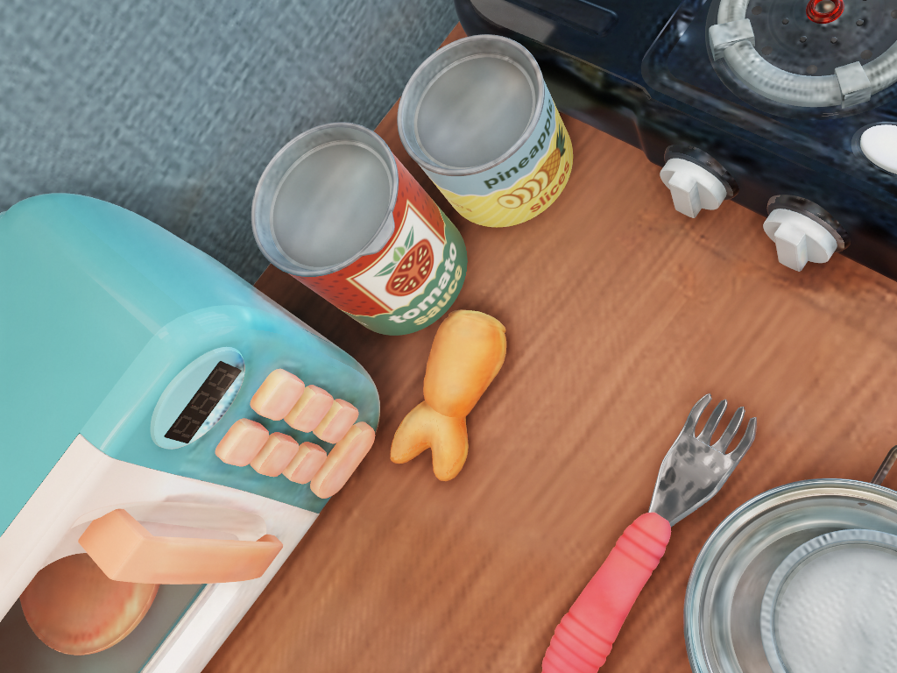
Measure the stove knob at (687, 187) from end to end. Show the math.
Real size ≈ 2.9 cm
Opposite edges: (661, 170), (718, 208)
Apparent size = √((718 − 661)² + (208 − 170)²) = 69 px
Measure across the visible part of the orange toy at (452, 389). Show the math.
Real size ≈ 6.3 cm
Opposite edges: (430, 447), (482, 313)
Apparent size = √((482 − 430)² + (447 − 313)²) = 144 px
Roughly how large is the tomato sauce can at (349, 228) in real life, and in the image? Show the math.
Real size ≈ 10.3 cm
Opposite edges: (282, 147), (429, 325)
Apparent size = √((429 − 282)² + (325 − 147)²) = 231 px
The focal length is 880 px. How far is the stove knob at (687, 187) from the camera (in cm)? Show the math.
Distance from the camera = focal length × real size ÷ apparent size = 880 × 2.9 ÷ 69 = 37.0 cm
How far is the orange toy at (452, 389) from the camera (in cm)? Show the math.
Distance from the camera = focal length × real size ÷ apparent size = 880 × 6.3 ÷ 144 = 38.5 cm
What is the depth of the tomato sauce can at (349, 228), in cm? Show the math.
Distance from the camera = focal length × real size ÷ apparent size = 880 × 10.3 ÷ 231 = 39.2 cm
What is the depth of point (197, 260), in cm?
32.8
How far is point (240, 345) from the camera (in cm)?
29.0
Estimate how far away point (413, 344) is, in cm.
41.5
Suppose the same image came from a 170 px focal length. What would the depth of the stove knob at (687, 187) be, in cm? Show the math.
Distance from the camera = focal length × real size ÷ apparent size = 170 × 2.9 ÷ 69 = 7.1 cm
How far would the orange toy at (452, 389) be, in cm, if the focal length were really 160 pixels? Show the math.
Distance from the camera = focal length × real size ÷ apparent size = 160 × 6.3 ÷ 144 = 7.0 cm
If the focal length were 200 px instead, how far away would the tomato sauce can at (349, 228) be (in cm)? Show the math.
Distance from the camera = focal length × real size ÷ apparent size = 200 × 10.3 ÷ 231 = 8.9 cm
